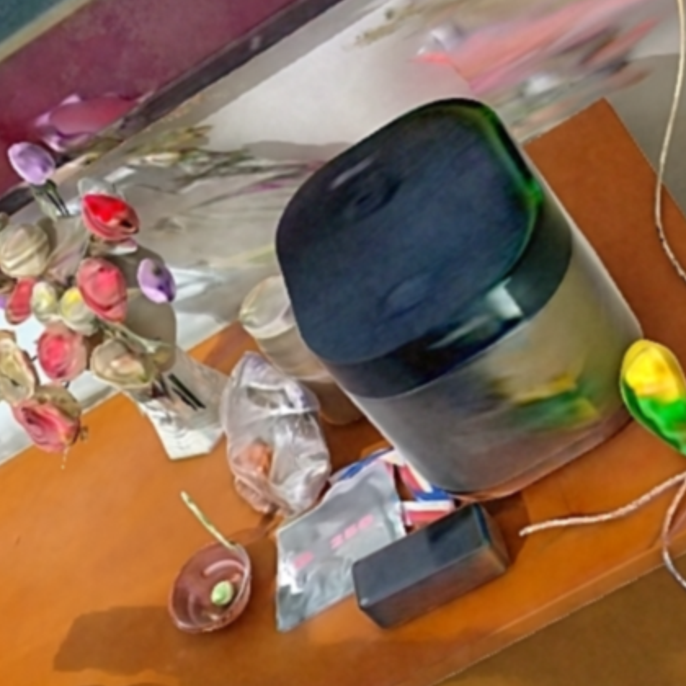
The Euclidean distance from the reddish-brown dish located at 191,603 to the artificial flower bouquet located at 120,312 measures 0.3 meters.
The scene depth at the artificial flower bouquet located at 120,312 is 1.3 meters.
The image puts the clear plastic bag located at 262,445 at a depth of 1.4 meters.
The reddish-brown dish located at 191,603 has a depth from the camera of 1.4 meters.
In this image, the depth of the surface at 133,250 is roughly 1.3 meters.
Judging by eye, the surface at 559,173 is 1.5 meters from the camera.
